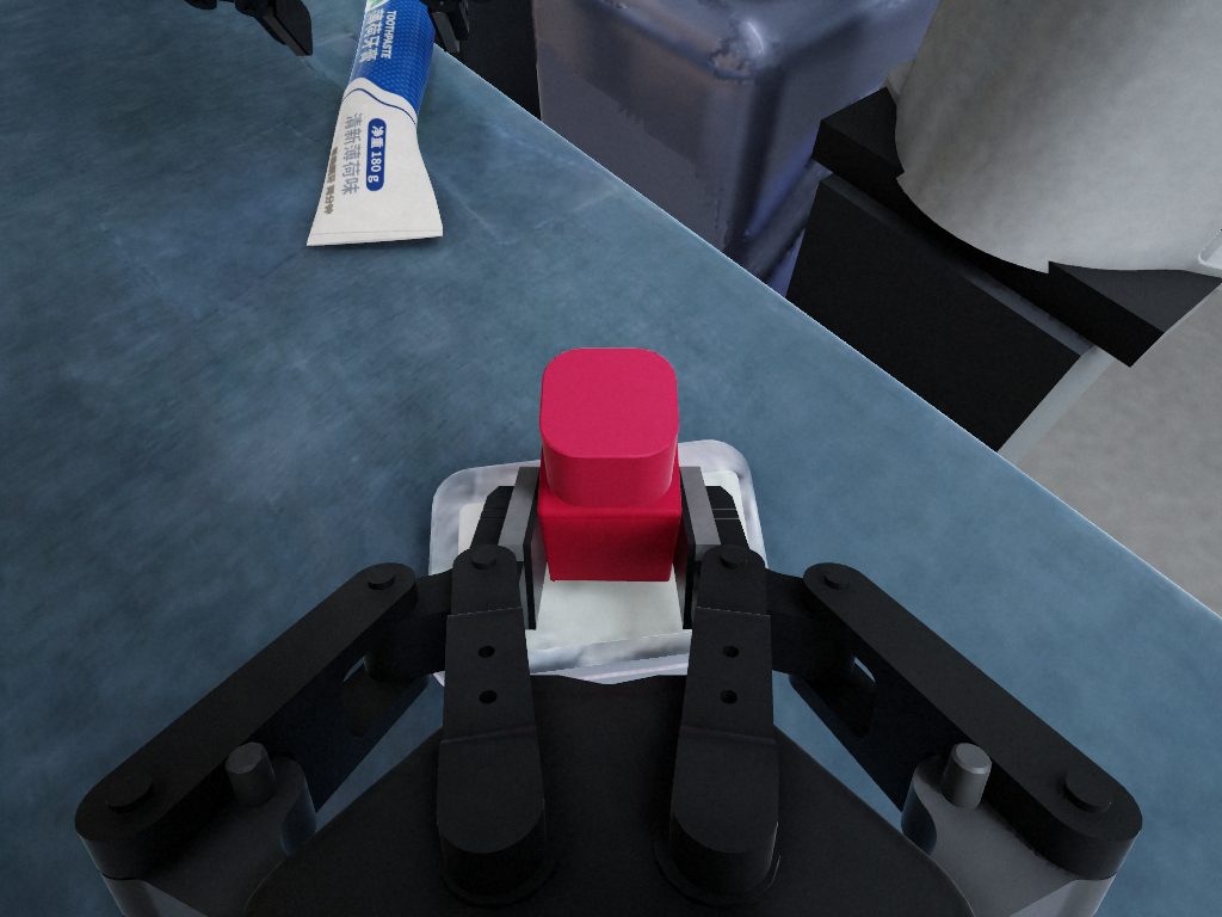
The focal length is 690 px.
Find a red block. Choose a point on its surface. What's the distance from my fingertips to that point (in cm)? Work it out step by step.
Where the fingertips would meet: pixel (609, 511), depth: about 17.0 cm
Red block: pixel (635, 525), depth: about 15.2 cm
Forward = object depth - fingertip depth = 15.2 - 17.0 = -1.8 cm
Right of the fingertips: about 0.6 cm
Down from the fingertips: about 0.2 cm
Total distance = sqrt(forward^2 + right^2 + down^2) = sqrt((-1.8)^2 + 0.6^2 + 0.2^2) = 1.9 cm
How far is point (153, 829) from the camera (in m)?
0.083
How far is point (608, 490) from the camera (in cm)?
14.2
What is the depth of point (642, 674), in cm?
18.9
